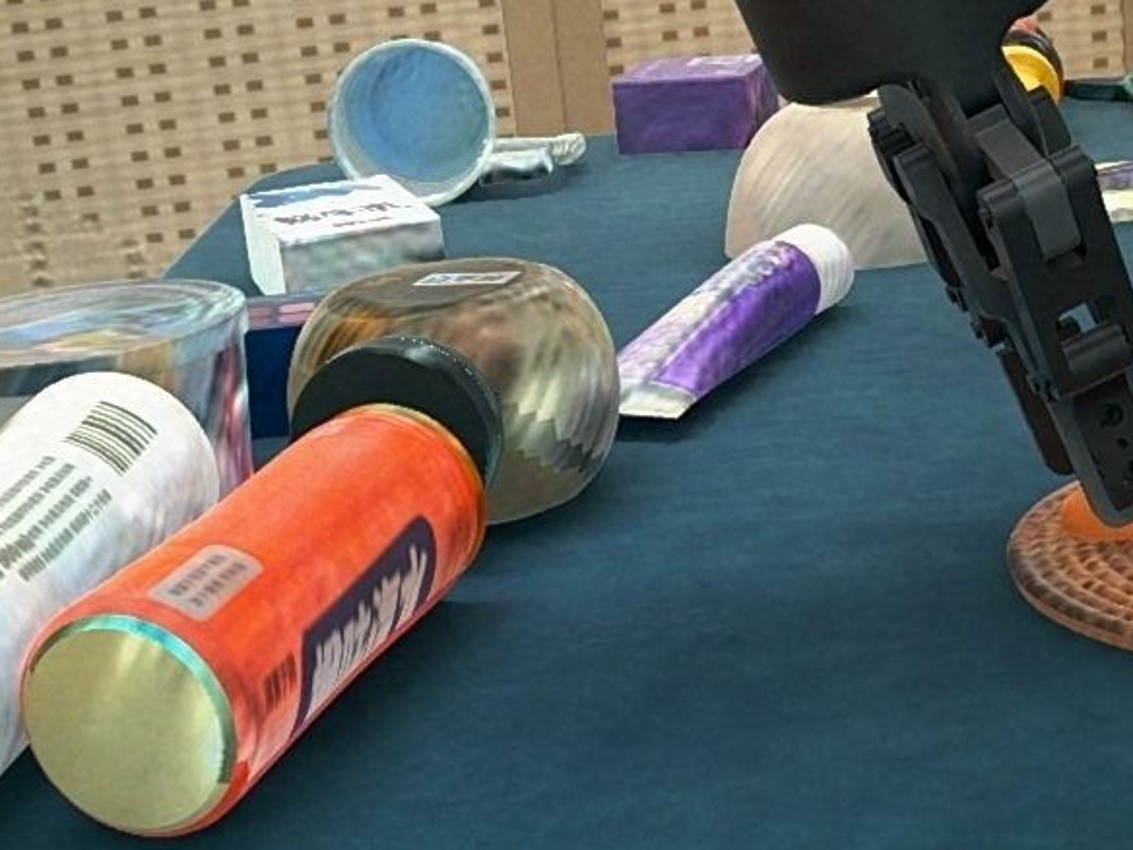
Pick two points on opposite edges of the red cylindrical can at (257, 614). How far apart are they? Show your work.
True size ≈ 5.2 cm
Opposite edges: (176, 533), (337, 694)
Apparent size = √((337 - 176)² + (694 - 533)²) = 228 px
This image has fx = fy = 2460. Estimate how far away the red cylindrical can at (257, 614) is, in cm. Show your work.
Depth = focal length · true size / apparent size = 2460 · 5.2 / 228 = 56.1 cm
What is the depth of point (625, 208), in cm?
114.1
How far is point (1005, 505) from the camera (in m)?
0.69
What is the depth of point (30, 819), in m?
0.55
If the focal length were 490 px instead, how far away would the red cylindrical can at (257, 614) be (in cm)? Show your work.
Depth = focal length · true size / apparent size = 490 · 5.2 / 228 = 11.2 cm
